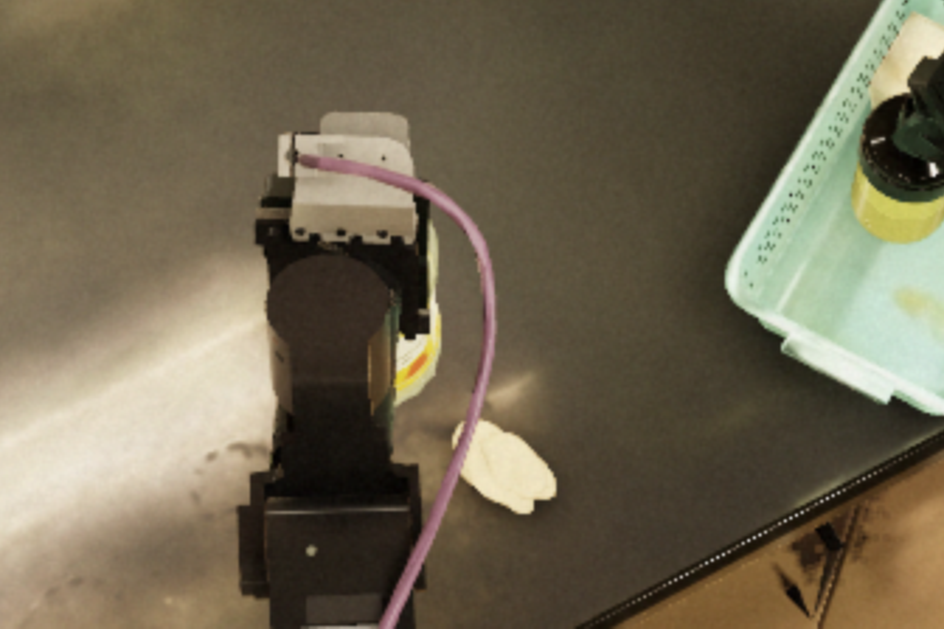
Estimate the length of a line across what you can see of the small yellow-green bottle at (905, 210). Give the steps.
Real size ≈ 5.7 cm
Endpoints: (851, 195), (941, 221)
Size in the image = √((941 − 851)² + (221 − 195)²) = 94 px
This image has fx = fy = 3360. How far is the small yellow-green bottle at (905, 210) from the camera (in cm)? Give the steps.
Distance from the camera = focal length × real size ÷ size in the image = 3360 × 5.7 ÷ 94 = 203.7 cm
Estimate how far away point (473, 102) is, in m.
2.178
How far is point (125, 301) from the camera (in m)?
2.120
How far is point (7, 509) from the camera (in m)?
2.056
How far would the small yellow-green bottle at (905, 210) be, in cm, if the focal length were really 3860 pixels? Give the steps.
Distance from the camera = focal length × real size ÷ size in the image = 3860 × 5.7 ÷ 94 = 234.1 cm
